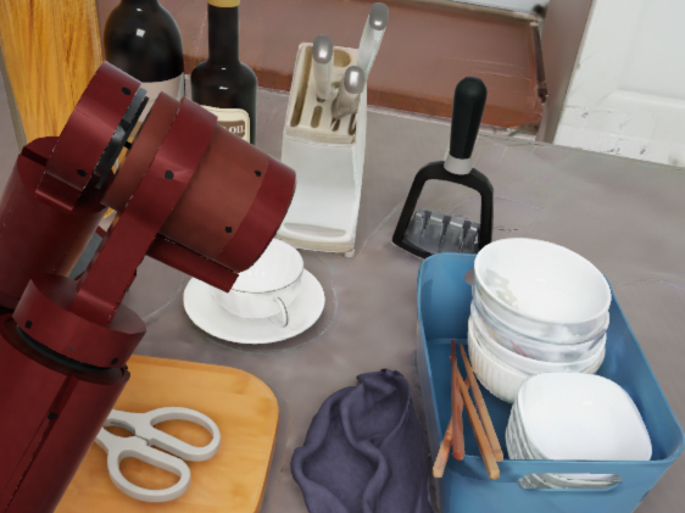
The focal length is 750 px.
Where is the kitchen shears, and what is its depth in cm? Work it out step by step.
Pixel: (148, 433)
Opposite edges: (107, 454), (215, 454)
Apparent size = 215 − 107 = 108 px
Physical size ≈ 7.8 cm
Depth = focal length × physical size / apparent size = 750 × 7.8 / 108 = 54.2 cm
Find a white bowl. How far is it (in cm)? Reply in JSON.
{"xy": [541, 279], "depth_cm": 67.8}
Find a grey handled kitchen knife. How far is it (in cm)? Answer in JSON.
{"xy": [367, 51], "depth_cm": 64.9}
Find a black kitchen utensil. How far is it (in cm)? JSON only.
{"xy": [435, 239], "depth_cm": 83.6}
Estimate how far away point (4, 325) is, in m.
0.353
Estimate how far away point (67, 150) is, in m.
0.317
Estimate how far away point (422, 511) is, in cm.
56.2
